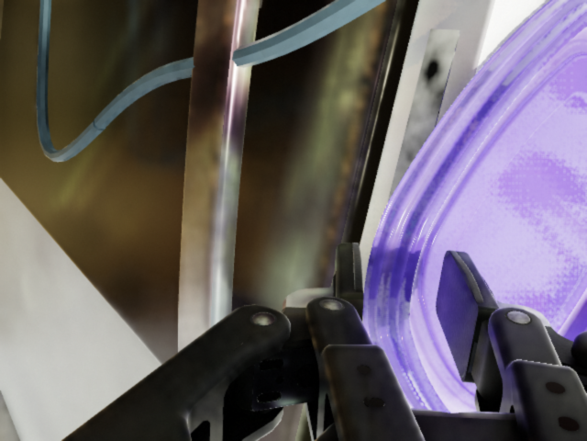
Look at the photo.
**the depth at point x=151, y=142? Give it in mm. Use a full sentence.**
Point x=151, y=142 has a depth from the camera of 375 millimetres.

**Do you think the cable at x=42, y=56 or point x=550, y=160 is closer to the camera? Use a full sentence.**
In this photo, of the cable at x=42, y=56 and point x=550, y=160, the one closer to the camera is point x=550, y=160.

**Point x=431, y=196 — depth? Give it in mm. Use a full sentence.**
In camera coordinates, point x=431, y=196 has a depth of 161 millimetres.

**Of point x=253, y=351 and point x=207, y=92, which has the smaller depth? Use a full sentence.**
Point x=253, y=351 and point x=207, y=92 differ in depth, and the closer of them is point x=253, y=351.

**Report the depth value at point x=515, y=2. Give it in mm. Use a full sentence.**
The distance from the camera to point x=515, y=2 is 175 millimetres.

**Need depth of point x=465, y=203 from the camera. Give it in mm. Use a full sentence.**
Seen from the camera, point x=465, y=203 lies at a depth of 181 millimetres.

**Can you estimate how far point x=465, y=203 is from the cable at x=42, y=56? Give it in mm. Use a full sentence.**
Taking depth into account, the cable at x=42, y=56 and point x=465, y=203 are 387 millimetres apart.

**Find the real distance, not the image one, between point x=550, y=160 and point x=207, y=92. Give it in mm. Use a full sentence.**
From point x=550, y=160 to point x=207, y=92 it is 142 millimetres.

